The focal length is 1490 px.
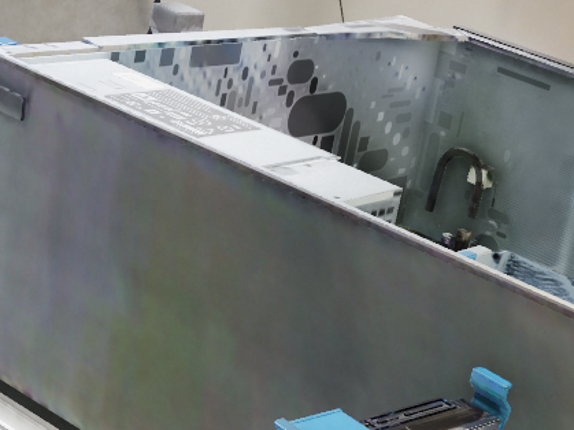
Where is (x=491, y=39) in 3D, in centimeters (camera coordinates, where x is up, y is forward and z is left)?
(12.4, 104.3, -14.3)

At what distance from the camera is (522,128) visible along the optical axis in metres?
1.033

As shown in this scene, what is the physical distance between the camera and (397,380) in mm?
623

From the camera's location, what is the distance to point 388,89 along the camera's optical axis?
1038mm

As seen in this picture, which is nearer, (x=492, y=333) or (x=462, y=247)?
(x=492, y=333)

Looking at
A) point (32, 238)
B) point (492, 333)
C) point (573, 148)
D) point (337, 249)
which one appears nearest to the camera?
point (492, 333)

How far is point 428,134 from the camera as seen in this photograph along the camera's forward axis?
3.570 feet

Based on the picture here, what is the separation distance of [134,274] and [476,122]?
0.411m

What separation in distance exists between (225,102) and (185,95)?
13.3 centimetres

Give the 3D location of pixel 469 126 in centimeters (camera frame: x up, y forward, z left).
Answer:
(6.3, 106.3, -13.0)

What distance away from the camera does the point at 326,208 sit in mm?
636

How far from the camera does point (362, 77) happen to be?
39.69 inches

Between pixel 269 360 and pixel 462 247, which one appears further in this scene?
pixel 462 247

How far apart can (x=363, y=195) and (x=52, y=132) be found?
0.168 metres

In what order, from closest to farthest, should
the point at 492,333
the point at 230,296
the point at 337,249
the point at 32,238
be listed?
the point at 492,333, the point at 337,249, the point at 230,296, the point at 32,238

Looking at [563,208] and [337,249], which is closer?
[337,249]

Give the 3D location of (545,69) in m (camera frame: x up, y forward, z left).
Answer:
(0.100, 1.013, -0.177)

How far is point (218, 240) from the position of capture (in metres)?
0.678

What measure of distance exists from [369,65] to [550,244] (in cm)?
17.8

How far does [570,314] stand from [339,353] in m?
0.117

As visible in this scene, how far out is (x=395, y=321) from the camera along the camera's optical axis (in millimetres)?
620

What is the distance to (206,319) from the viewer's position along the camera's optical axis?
690mm

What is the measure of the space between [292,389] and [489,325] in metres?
0.112
